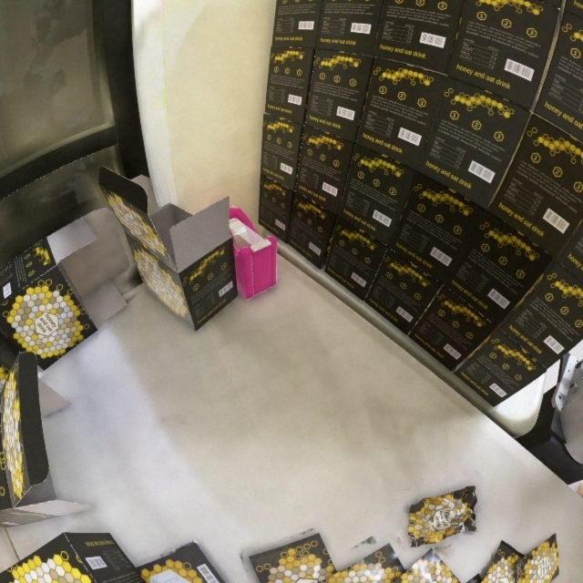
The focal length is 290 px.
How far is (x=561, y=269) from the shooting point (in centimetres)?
19.0

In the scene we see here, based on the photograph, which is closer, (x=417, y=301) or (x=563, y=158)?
(x=563, y=158)

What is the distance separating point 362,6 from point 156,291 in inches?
18.10

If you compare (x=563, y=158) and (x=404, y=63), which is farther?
(x=404, y=63)

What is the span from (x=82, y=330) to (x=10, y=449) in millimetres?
216

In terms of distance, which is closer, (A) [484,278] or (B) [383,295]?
(A) [484,278]

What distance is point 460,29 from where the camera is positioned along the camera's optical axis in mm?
150

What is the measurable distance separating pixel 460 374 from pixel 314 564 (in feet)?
1.004

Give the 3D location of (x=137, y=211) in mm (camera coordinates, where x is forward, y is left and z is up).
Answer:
(241, 148, 76)

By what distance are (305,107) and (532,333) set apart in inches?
15.73

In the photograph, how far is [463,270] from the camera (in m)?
0.285

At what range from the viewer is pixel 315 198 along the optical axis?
0.409m

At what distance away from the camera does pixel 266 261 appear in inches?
15.58

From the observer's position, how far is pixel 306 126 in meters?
0.350

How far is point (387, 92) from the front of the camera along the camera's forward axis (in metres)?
0.245

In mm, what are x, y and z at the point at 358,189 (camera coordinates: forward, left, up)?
(346, -86, 130)

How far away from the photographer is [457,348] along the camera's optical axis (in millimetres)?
333
